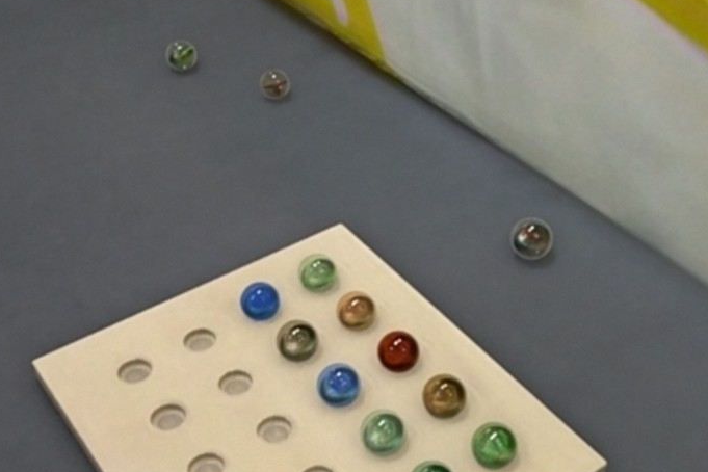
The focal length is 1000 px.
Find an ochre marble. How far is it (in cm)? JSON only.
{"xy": [449, 398], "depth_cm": 31.5}
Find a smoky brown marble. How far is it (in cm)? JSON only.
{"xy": [306, 339], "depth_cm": 33.2}
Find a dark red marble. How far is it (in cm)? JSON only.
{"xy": [404, 356], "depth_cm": 32.9}
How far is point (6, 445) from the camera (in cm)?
31.6
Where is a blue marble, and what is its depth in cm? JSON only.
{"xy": [333, 377], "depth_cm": 31.8}
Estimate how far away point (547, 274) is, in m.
0.386
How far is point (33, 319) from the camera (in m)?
0.359
